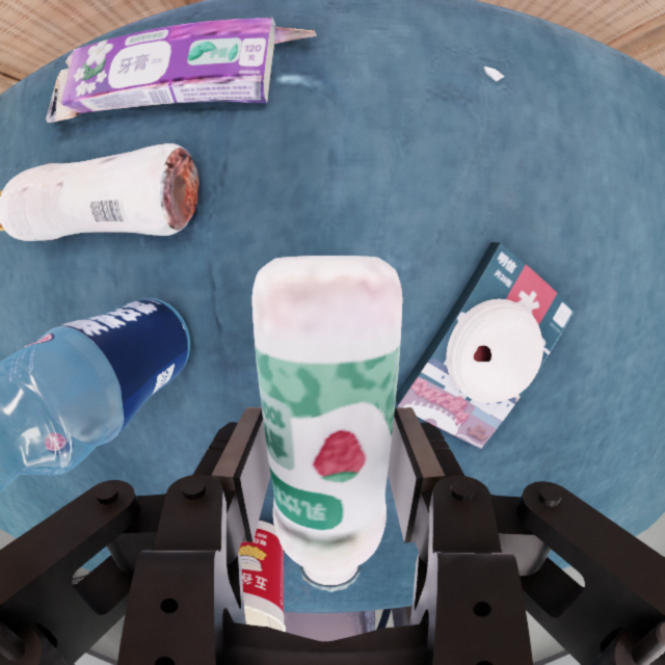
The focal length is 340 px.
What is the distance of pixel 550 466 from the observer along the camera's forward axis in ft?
0.979

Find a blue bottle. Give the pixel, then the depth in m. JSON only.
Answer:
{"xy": [105, 386], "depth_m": 0.141}

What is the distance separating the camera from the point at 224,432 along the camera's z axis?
0.299 feet

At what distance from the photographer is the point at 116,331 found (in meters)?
0.167

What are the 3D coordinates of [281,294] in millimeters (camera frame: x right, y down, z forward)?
(-11, -8, 70)

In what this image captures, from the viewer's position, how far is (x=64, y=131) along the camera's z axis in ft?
0.683

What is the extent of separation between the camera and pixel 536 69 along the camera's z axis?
0.196 m

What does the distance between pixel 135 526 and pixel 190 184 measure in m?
0.224

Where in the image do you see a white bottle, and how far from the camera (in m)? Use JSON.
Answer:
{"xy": [166, 188], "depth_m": 0.176}

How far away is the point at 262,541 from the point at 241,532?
269 mm

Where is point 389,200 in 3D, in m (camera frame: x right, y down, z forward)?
(0.042, -0.097, 0.233)

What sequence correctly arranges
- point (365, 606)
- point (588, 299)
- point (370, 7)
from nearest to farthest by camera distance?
point (370, 7) → point (588, 299) → point (365, 606)

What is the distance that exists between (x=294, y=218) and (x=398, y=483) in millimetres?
202

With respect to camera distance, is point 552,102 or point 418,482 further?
point 552,102

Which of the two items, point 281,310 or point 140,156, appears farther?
point 140,156

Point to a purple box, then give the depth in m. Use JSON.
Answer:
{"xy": [88, 86], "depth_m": 0.170}

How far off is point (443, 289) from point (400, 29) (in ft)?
0.730

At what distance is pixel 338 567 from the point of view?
89 millimetres

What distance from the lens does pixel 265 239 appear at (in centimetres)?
24.1

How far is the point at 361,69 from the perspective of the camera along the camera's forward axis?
205 mm
